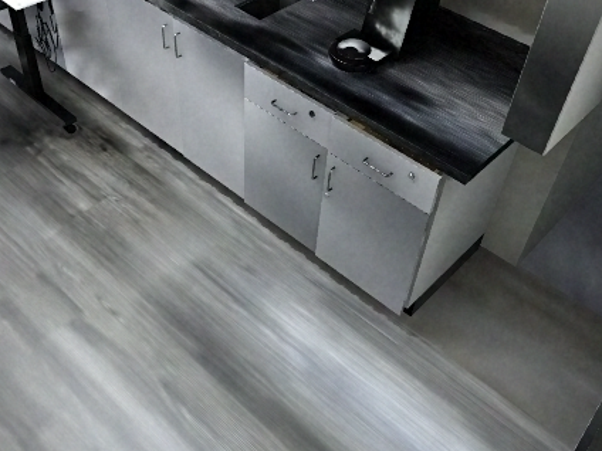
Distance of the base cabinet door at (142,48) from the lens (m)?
2.85 meters
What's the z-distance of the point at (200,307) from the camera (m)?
2.64 meters
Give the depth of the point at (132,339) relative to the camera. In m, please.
2.51 meters
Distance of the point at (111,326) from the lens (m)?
2.55 meters
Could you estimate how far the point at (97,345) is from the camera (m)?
2.49 meters
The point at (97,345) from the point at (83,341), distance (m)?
0.06 meters
